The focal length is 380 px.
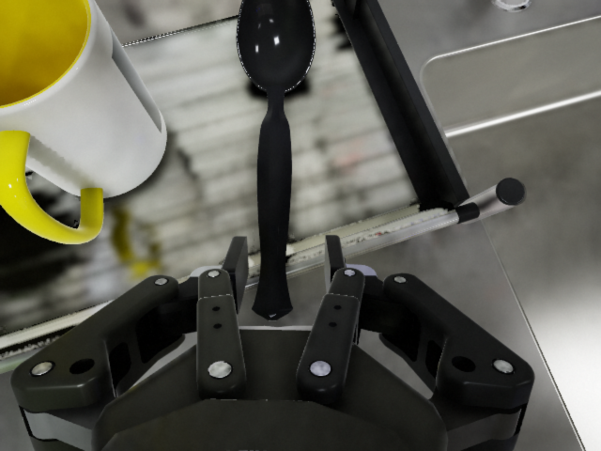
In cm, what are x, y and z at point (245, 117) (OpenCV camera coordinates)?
(-3.9, -7.6, 27.2)

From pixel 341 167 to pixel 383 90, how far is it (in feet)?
0.22

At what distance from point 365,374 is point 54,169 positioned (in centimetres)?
19.1

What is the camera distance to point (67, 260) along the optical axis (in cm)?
24.3

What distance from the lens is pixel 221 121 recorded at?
271 mm

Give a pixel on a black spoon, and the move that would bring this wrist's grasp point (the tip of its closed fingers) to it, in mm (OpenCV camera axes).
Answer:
(266, 53), offset (-17, -138, 81)

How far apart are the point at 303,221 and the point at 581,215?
43.0cm

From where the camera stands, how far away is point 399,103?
0.27 m

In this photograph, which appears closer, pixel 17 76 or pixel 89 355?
pixel 89 355

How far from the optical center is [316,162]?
26.4cm

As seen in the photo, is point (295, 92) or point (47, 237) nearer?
point (47, 237)

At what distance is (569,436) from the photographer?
26.4 cm

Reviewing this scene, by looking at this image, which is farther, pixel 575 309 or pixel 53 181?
pixel 575 309

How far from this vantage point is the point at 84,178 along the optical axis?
217 millimetres

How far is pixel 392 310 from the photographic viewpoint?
141 millimetres

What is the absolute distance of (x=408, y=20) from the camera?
0.36 meters

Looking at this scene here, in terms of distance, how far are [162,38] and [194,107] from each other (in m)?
0.06

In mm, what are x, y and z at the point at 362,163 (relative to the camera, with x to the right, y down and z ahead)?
(42, -42, 265)
